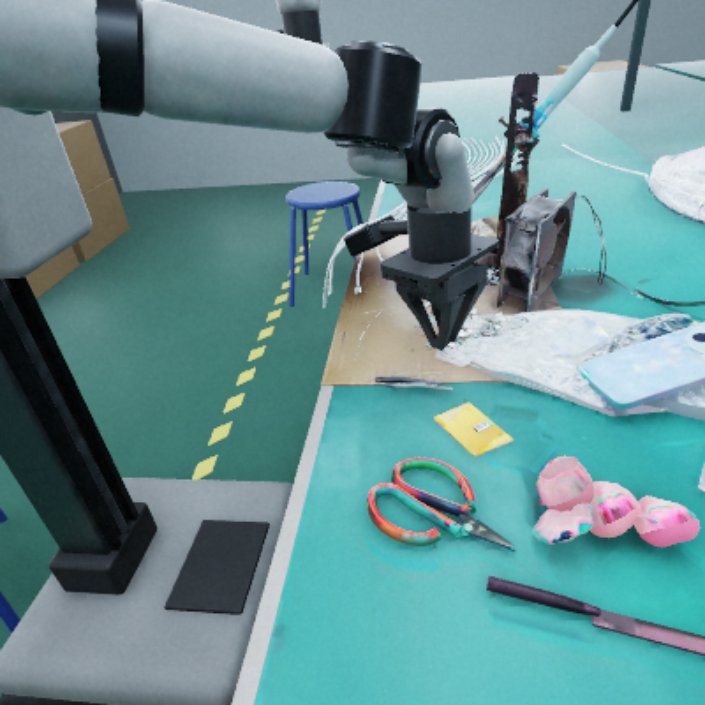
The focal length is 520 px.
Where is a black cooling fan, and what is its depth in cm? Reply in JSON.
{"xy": [541, 265], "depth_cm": 63.0}
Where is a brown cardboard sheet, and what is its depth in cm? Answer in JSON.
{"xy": [390, 332], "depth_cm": 61.9}
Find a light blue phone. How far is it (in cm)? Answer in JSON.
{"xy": [649, 358], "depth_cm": 49.0}
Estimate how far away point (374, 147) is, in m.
0.353
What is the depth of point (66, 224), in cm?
67.2
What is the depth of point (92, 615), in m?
0.957
